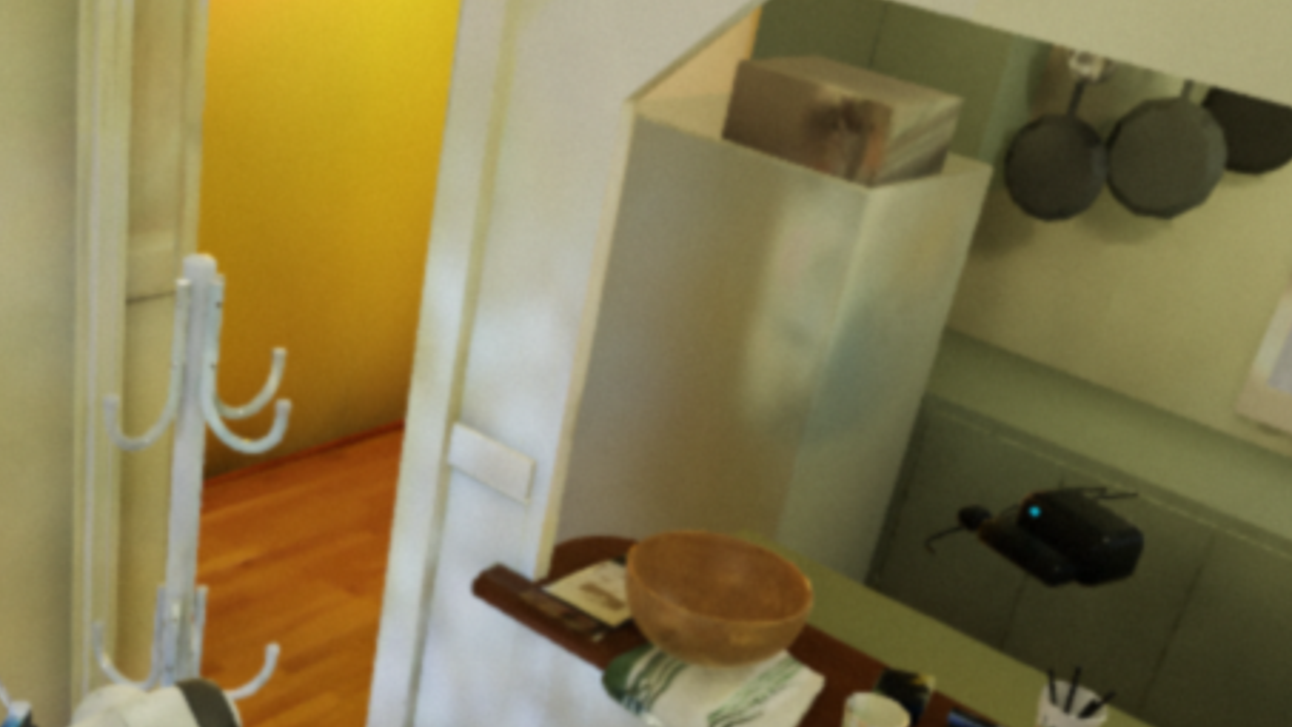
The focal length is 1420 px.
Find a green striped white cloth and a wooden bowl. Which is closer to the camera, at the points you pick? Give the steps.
Green striped white cloth: at (703, 719), depth ≈ 201.8 cm
Wooden bowl: at (674, 574), depth ≈ 223.4 cm
Compare the depths: 201.8 < 223.4
Closer: green striped white cloth
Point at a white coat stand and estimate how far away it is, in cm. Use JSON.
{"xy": [206, 317], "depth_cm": 176.0}
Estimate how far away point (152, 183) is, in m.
2.80
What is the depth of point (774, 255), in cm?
326.2
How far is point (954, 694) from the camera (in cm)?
250.3
